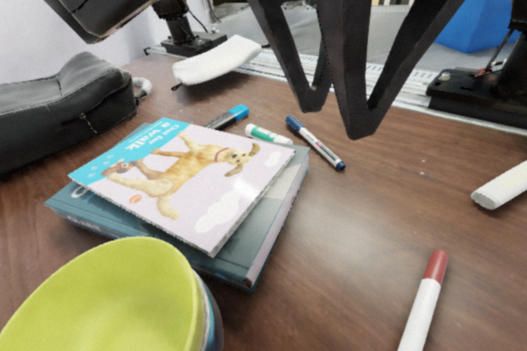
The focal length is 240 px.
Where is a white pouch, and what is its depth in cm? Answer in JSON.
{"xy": [193, 72], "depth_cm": 47.7}
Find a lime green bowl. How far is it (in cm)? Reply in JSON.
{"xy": [117, 314], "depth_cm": 17.3}
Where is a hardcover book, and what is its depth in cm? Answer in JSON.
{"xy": [256, 240], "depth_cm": 20.4}
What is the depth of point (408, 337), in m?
0.163
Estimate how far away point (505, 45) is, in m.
0.439
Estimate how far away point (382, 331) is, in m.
0.177
